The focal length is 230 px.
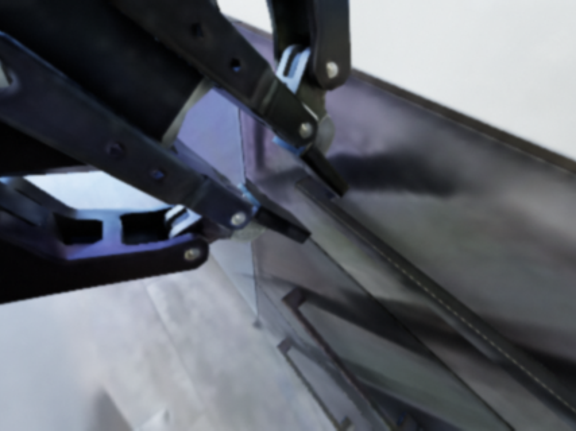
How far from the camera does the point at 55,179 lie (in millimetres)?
1205

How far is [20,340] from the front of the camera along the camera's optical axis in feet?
2.45

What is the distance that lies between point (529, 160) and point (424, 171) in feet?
0.13

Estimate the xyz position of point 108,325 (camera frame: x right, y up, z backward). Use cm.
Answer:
(-58.0, -35.9, -78.3)

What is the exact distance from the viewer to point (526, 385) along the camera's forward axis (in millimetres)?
98

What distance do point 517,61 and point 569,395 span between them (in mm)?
135

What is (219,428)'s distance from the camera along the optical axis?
628mm

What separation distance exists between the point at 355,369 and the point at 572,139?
342mm

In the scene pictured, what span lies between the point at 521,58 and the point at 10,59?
0.13m

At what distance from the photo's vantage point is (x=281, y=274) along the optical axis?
0.37 meters

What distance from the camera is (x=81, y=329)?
2.533ft

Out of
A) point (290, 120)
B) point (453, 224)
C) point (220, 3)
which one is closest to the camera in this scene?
point (290, 120)

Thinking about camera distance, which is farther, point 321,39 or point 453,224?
point 453,224

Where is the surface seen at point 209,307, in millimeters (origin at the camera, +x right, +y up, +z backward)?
(-273, -330, -835)

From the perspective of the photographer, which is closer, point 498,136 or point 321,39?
point 321,39

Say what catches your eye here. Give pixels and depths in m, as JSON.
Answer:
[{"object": "cabinet drawer", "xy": [292, 346], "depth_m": 0.538}]

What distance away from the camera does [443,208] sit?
118 millimetres

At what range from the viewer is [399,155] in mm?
124
